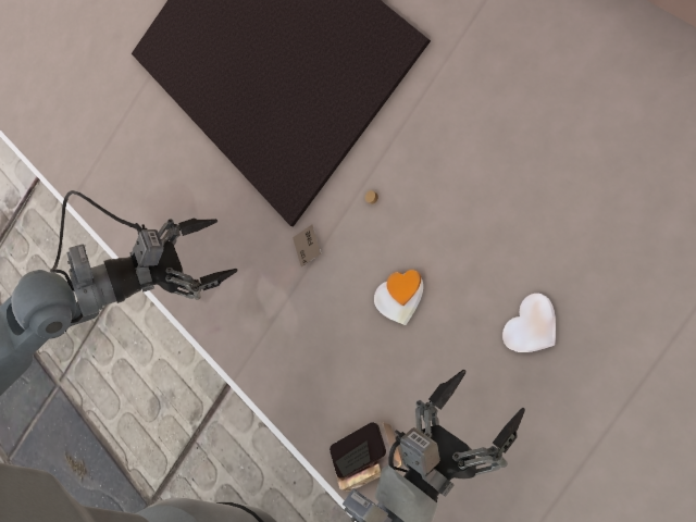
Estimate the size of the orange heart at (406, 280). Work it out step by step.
True span ≈ 5.5 cm
Edge pixels: (391, 296), (416, 271)
Span in the image = √((416 − 391)² + (296 − 271)²) = 35 px
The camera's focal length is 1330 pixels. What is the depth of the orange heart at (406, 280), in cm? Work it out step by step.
Depth = focal length × true span / span in the image = 1330 × 5.5 / 35 = 209.0 cm
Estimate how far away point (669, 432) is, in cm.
172.1
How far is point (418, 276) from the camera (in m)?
2.013
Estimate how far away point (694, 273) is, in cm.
175.7
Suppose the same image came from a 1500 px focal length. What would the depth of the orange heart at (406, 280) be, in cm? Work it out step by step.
Depth = focal length × true span / span in the image = 1500 × 5.5 / 35 = 235.7 cm
